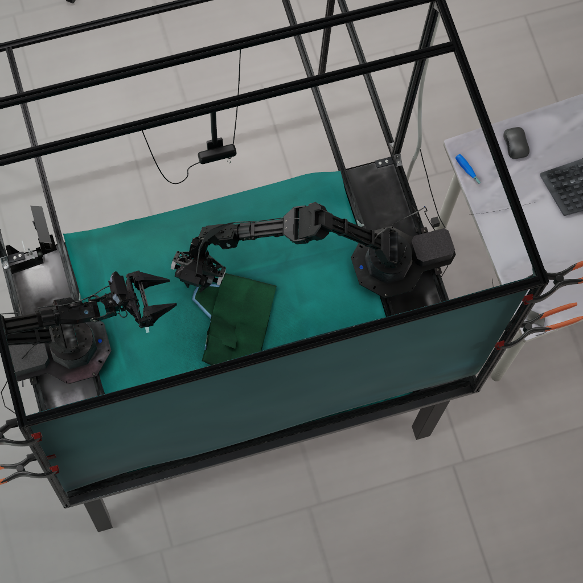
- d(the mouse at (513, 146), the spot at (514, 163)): 0.05 meters
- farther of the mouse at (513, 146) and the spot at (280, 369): the mouse at (513, 146)
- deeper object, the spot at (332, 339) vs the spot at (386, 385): the spot at (386, 385)
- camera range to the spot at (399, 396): 4.48 meters
